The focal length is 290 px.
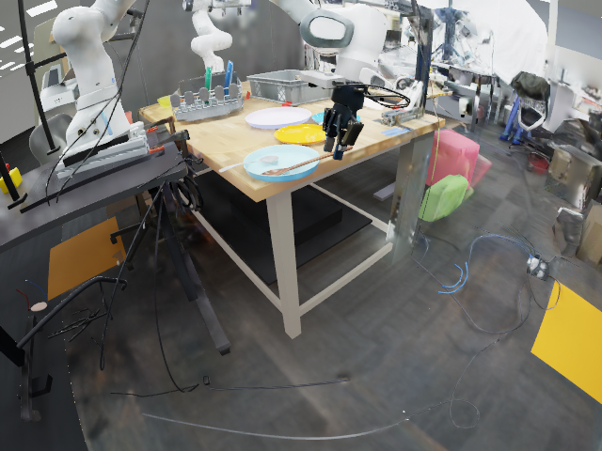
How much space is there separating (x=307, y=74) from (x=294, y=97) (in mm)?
658

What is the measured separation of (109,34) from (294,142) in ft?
2.110

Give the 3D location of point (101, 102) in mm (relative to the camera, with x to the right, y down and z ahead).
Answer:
(-529, -325, 581)

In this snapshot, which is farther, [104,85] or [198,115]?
[198,115]

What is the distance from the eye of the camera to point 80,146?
0.600m

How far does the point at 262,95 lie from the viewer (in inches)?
51.55

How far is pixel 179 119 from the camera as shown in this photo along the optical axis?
1.055 m

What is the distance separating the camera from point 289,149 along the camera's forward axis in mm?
745

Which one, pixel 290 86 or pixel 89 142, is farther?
pixel 290 86

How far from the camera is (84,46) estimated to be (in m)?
0.461

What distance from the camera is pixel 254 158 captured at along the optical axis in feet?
2.346

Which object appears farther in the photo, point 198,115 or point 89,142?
point 198,115

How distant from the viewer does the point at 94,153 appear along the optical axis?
61.3 centimetres

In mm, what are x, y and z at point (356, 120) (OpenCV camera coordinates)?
(114, -218, 562)

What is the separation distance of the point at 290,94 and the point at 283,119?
0.227 metres

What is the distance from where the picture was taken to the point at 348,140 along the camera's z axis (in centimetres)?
58.2

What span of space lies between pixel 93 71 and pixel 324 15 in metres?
0.584
